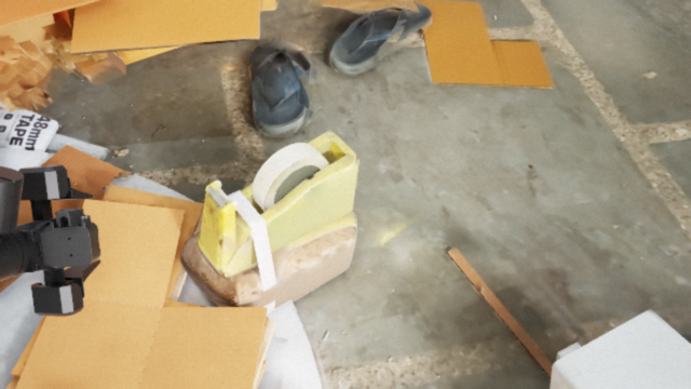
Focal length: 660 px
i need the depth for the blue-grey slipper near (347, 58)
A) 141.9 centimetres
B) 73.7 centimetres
A

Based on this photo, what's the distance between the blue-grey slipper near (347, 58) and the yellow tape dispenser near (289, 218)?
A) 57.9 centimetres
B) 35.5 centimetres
A

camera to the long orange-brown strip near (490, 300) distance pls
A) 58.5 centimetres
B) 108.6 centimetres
B

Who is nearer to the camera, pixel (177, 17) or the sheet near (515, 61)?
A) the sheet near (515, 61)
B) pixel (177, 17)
B

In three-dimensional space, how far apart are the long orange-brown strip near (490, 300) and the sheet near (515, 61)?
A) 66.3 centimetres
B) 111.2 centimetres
A

